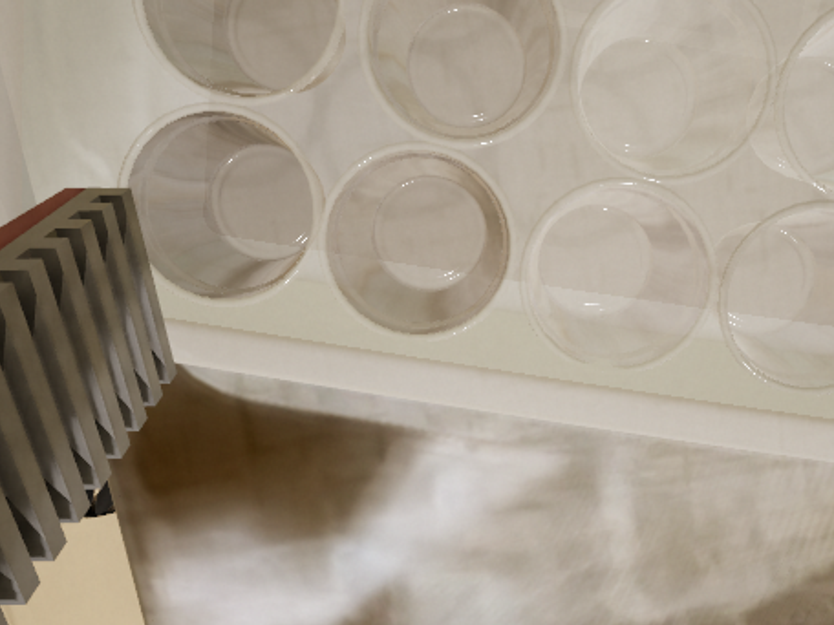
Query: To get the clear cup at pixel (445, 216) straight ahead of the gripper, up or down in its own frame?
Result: down
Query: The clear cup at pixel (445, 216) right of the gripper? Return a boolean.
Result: False
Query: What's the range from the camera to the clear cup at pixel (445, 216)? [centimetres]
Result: 20.5
